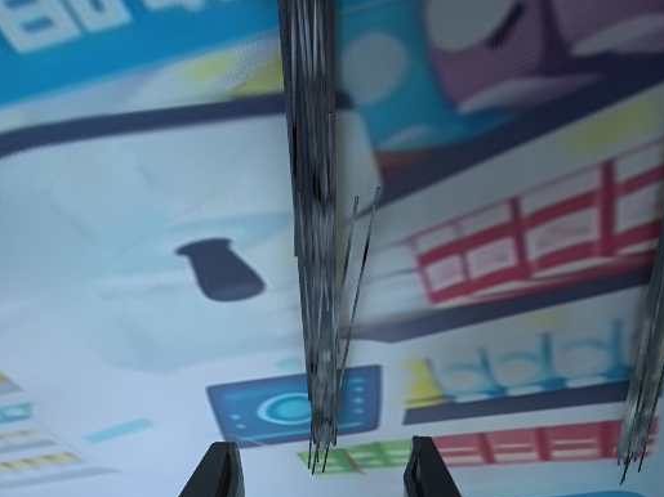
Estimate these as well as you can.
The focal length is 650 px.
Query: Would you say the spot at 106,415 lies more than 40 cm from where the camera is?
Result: Nope
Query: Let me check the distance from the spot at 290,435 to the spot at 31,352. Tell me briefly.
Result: Close to 9.1 cm.
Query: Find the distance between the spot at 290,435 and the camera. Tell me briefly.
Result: 23.3 cm from the camera.
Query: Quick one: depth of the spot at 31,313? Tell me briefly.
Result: Depth: 18.1 cm.
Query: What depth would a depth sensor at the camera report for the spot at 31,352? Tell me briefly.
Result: About 19.5 cm.
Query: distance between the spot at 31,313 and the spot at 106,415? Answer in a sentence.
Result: They're about 5.6 cm apart.
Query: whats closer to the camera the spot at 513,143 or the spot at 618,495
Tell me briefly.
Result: Going with the spot at 513,143.
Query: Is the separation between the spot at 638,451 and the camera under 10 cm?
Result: Nope
